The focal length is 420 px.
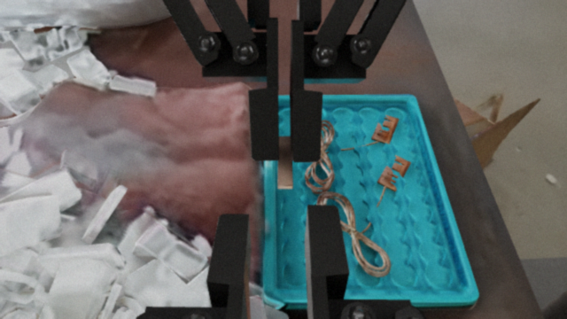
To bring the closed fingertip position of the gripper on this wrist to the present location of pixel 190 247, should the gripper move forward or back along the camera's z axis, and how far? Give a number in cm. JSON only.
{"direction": "forward", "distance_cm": 6.2}

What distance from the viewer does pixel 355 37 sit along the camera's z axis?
113mm

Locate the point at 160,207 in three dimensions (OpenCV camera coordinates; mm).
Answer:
(-56, 22, 193)

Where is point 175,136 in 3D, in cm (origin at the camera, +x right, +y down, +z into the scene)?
(-6.0, -1.3, 23.6)

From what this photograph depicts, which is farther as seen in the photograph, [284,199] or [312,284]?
[284,199]

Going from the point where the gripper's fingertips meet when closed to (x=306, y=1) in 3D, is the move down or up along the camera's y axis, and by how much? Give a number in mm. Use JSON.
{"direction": "up", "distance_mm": 60}

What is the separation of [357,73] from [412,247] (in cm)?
10.9

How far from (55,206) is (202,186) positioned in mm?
65

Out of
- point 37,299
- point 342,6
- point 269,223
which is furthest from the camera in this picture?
point 269,223

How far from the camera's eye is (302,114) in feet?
0.373

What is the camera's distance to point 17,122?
215 mm

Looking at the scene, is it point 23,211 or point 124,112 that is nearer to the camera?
point 23,211

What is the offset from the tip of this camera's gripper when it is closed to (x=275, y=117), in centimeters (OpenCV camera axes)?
(-0.1, -2.8, 0.5)

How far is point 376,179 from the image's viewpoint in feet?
0.733

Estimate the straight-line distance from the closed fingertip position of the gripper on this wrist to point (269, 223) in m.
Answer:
0.087

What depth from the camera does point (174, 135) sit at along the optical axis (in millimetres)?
237

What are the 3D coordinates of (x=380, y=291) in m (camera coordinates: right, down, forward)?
(0.040, 0.055, 0.177)

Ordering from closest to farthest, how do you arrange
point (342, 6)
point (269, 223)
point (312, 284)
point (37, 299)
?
point (312, 284)
point (342, 6)
point (37, 299)
point (269, 223)

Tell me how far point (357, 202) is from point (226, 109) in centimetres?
9.4

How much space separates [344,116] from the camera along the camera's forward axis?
255 millimetres

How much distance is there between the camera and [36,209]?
14.8 cm

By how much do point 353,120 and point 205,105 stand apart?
3.47 inches

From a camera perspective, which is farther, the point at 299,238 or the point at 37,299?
the point at 299,238

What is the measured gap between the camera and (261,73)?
116 mm

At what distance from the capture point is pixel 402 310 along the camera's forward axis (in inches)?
3.24

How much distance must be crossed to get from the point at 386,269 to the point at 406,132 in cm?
9.3

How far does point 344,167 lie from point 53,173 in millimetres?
138
